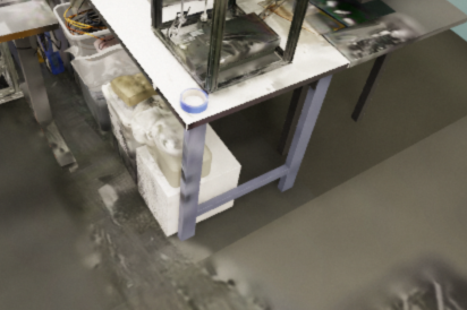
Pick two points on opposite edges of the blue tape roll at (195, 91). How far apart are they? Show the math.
Actual size ≈ 10.0 cm
Edges: (179, 101), (208, 101)
Size in the image = 208 - 179 = 29 px
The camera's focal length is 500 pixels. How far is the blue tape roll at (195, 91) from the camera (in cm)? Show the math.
Distance from the camera = focal length × actual size / size in the image = 500 × 10.0 / 29 = 172.4 cm
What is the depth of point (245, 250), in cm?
242.7
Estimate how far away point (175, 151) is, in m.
1.98
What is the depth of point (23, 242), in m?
2.30
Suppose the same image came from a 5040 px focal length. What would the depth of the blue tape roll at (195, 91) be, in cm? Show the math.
Distance from the camera = focal length × actual size / size in the image = 5040 × 10.0 / 29 = 1737.9 cm
